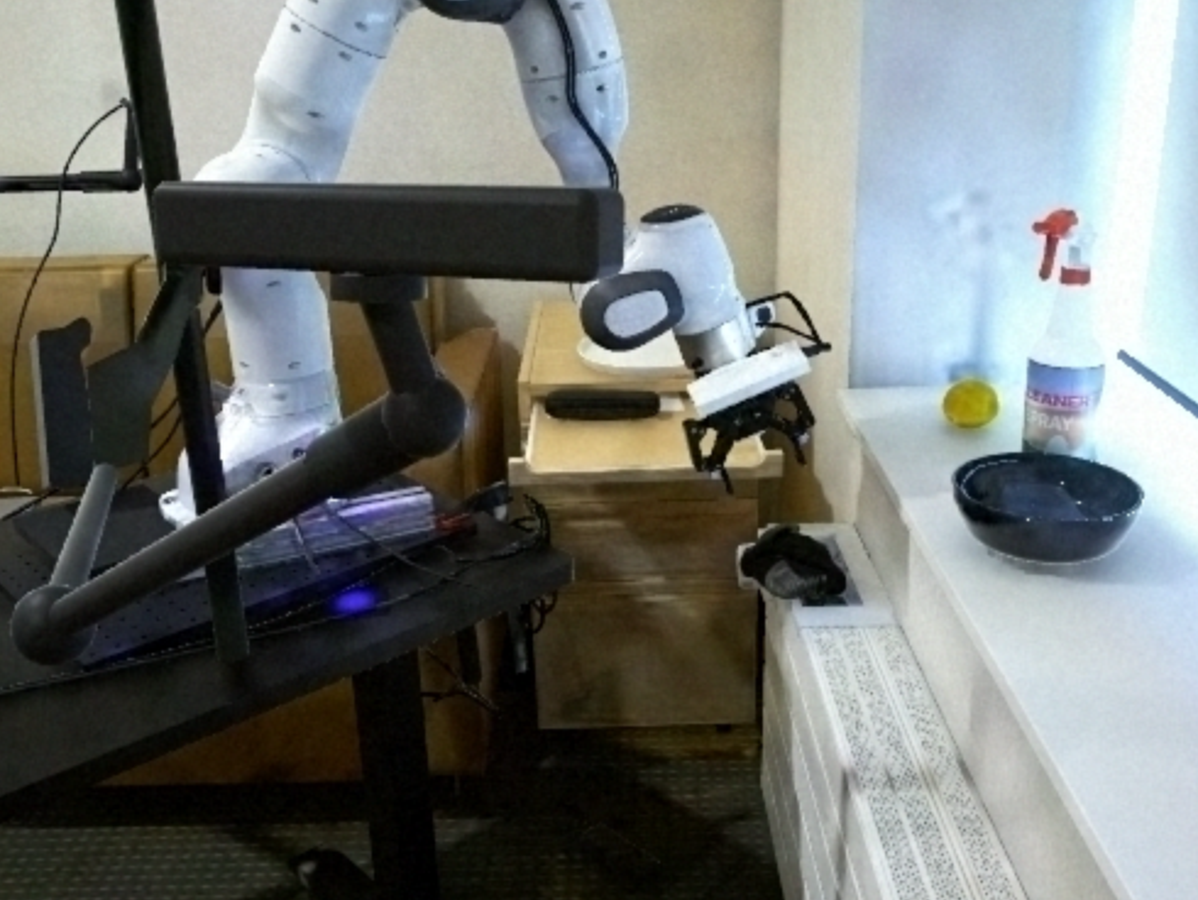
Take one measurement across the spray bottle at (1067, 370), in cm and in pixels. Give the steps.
Real size ≈ 8.3 cm
Opposite edges: (1027, 366), (1104, 374)
Size in pixels = √((1104 − 1027)² + (374 − 366)²) = 77 px
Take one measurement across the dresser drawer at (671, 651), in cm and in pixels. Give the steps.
Real size ≈ 38.2 cm
Opposite edges: (535, 655), (754, 649)
Size in pixels = √((754 − 535)² + (655 − 649)²) = 219 px
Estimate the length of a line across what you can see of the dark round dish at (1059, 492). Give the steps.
Real size ≈ 16.9 cm
Opposite edges: (959, 508), (1141, 508)
Size in pixels = 1141 − 959 = 182 px
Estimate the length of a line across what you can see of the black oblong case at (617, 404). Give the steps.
Real size ≈ 18.2 cm
Opposite edges: (543, 404), (660, 404)
Size in pixels = 660 − 543 = 117 px
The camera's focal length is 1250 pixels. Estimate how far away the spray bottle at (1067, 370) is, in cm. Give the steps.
Depth = focal length × real size ÷ size in pixels = 1250 × 8.3 ÷ 77 = 134.7 cm
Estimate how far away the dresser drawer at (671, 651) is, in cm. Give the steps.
Depth = focal length × real size ÷ size in pixels = 1250 × 38.2 ÷ 219 = 218.0 cm
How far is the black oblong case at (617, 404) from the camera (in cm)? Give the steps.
Depth = focal length × real size ÷ size in pixels = 1250 × 18.2 ÷ 117 = 194.4 cm
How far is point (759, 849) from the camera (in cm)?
204.4
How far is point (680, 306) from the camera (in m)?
1.355
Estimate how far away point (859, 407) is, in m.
1.713
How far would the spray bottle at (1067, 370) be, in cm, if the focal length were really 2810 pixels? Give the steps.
Depth = focal length × real size ÷ size in pixels = 2810 × 8.3 ÷ 77 = 302.9 cm
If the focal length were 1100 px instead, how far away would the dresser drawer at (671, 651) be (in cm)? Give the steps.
Depth = focal length × real size ÷ size in pixels = 1100 × 38.2 ÷ 219 = 191.9 cm
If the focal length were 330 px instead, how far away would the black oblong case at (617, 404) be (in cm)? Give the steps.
Depth = focal length × real size ÷ size in pixels = 330 × 18.2 ÷ 117 = 51.3 cm
